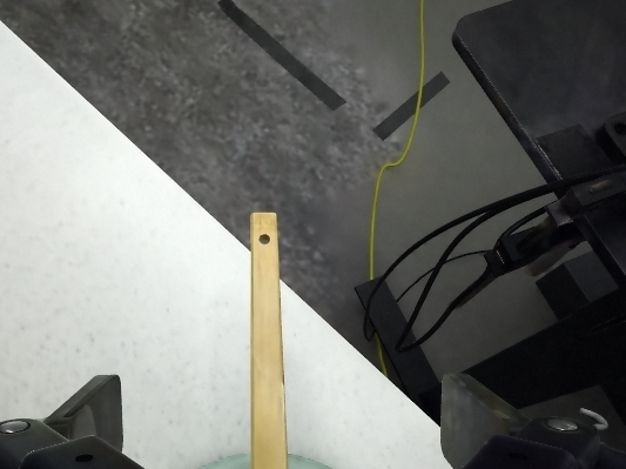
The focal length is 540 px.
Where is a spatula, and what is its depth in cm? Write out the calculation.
Pixel: (261, 320)
Edge pixels: (250, 350), (282, 350)
Apparent span = 282 - 250 = 32 px
Physical span ≈ 1.4 cm
Depth = focal length * physical span / apparent span = 540 * 1.4 / 32 = 23.6 cm
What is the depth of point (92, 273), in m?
0.351
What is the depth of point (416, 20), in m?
1.600
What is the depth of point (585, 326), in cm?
56.5
